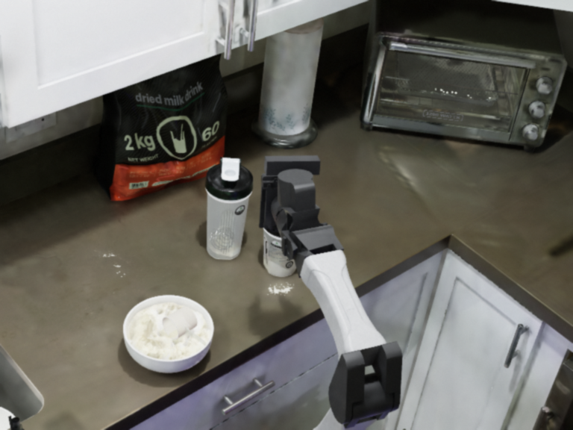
Compute the depth of the spot at [74, 55] in camera coordinates. [m] A rough figure will do. Format: JSON

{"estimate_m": 1.7}

Am I right that the bigger cup at [229, 222] is closer to the camera than the white paper towel roll at [277, 116], or not? Format: JSON

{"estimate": true}

depth from camera for the white bowl at [179, 366]
[m] A rough figure will do. Format: JSON

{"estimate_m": 1.8}

How far does the camera sit from the lid at [236, 181] (m)? A rough figure will do. Format: JSON

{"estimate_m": 2.0}

Find the depth of the spot at [527, 360]. [m] A rough figure will do. Format: JSON

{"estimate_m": 2.2}

In this picture, how far from the camera is the plastic scoop at [183, 323] (m)? A rough figure will do. Format: JSON

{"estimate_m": 1.9}

Along the viewing direction, how far away is the spot at [268, 273] (m)? A rough figure will do. Format: JSON

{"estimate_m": 2.1}

